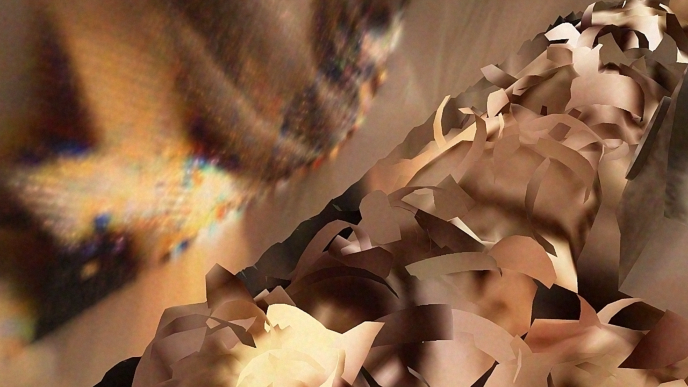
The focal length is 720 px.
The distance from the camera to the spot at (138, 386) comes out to 15.3 centimeters.
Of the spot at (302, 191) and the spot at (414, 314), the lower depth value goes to the spot at (414, 314).
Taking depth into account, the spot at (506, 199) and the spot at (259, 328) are 8.4 centimeters apart.
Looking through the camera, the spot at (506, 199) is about 20.7 centimeters away.
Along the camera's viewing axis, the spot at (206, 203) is 18.7 centimeters out.
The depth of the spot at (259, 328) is 16.4 centimeters.
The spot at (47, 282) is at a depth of 15.4 centimeters.
